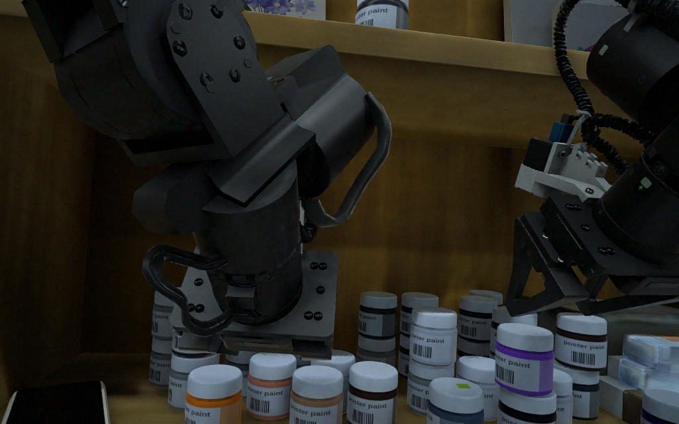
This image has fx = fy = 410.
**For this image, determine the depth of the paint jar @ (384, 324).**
roughly 50.1 cm

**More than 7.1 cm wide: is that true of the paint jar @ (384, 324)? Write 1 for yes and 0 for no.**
0

